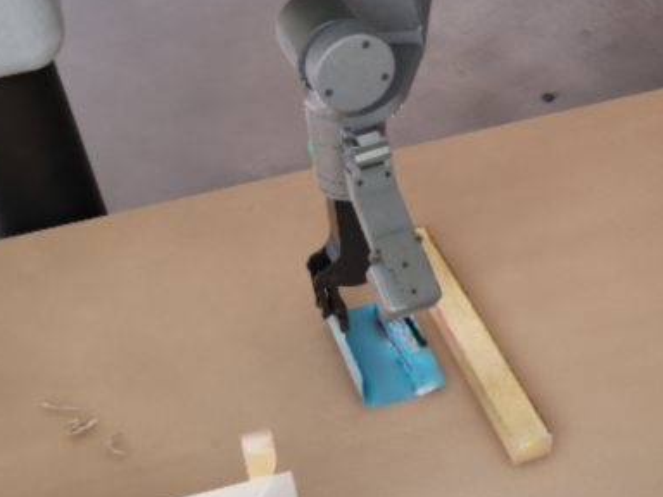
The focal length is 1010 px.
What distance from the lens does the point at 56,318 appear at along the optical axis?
99.2 cm

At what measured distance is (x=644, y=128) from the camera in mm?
1112

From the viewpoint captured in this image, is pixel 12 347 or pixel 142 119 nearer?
pixel 12 347

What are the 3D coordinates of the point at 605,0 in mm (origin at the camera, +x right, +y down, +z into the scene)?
(710, -643, 2604)

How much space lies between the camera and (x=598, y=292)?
3.158 ft

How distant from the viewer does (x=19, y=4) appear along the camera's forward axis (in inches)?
36.26

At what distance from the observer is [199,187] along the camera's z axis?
224.5cm

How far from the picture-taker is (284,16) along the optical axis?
698mm

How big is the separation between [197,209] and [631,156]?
47.0 centimetres

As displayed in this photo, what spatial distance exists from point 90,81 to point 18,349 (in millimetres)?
1666

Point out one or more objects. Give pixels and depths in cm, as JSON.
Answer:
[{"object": "light wooden stick", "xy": [508, 408], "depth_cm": 85.0}]

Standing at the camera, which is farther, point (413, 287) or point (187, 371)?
point (187, 371)

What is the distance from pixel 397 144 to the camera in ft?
7.522

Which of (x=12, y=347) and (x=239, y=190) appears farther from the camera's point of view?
(x=239, y=190)

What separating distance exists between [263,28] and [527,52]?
26.83 inches

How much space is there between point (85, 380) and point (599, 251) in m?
0.512

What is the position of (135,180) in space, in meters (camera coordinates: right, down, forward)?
(-0.438, -0.153, 2.275)

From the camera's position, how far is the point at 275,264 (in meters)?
1.017
